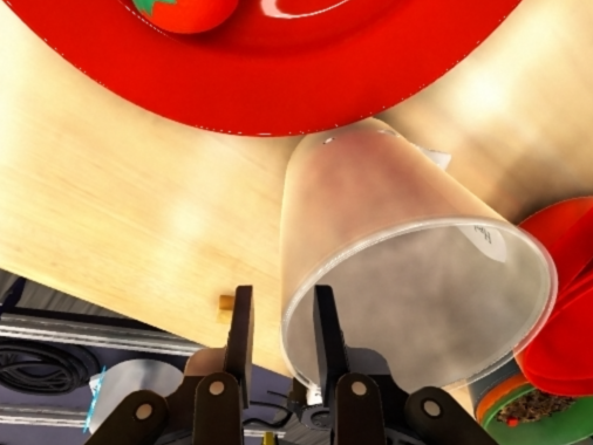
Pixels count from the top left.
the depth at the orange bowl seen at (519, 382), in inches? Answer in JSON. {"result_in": 11.9}
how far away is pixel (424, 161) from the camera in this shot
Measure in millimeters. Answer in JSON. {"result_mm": 159}
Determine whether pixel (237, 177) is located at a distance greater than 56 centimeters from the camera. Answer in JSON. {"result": false}
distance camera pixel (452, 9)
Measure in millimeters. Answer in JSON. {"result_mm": 171}
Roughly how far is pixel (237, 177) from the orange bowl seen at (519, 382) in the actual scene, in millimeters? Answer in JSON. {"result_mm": 270}
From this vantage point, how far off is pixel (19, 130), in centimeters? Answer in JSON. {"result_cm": 19.2}
